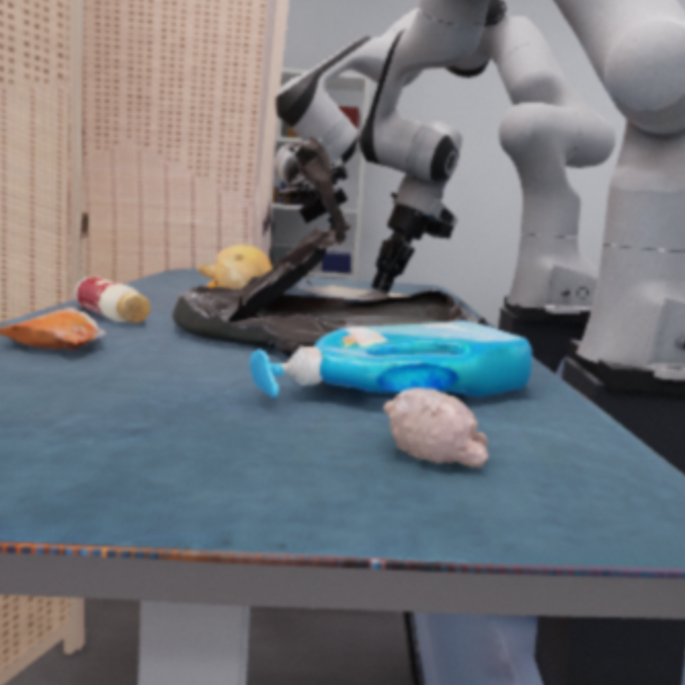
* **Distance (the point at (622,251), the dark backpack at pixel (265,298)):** 44.4 centimetres
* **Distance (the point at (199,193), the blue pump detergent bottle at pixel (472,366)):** 125.6 centimetres
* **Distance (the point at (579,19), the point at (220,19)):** 115.5 centimetres
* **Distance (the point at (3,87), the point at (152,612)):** 89.4 centimetres
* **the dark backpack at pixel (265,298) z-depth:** 85.8 centimetres
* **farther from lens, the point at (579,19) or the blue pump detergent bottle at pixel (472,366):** the point at (579,19)
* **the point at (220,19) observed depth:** 163.4 centimetres
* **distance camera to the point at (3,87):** 105.4 centimetres
